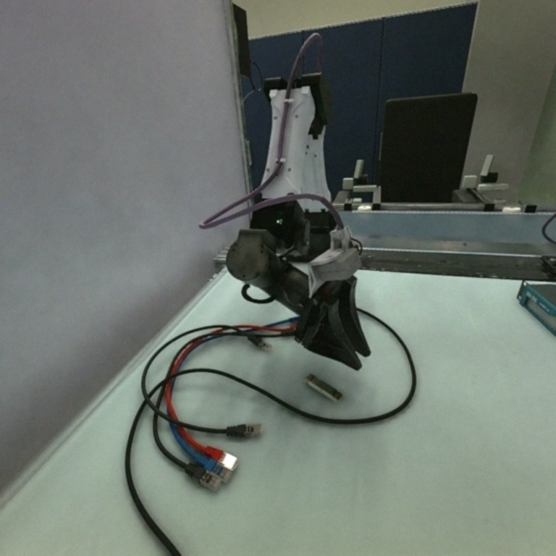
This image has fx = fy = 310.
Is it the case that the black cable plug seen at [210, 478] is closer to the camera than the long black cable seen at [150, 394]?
Yes
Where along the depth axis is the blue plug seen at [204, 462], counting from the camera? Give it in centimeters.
In this image, the depth of the blue plug seen at [204, 462] is roughly 35.8 centimetres.
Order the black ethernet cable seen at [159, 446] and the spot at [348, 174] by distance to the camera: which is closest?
Comparing how far the black ethernet cable seen at [159, 446] and the spot at [348, 174] are from the camera, the nearer is the black ethernet cable seen at [159, 446].
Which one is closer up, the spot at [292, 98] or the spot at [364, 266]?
Between the spot at [292, 98] and the spot at [364, 266], the one that comes first in depth is the spot at [292, 98].
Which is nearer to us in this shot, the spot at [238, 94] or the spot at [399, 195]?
Between the spot at [399, 195] and the spot at [238, 94], the nearer to the camera turns out to be the spot at [238, 94].
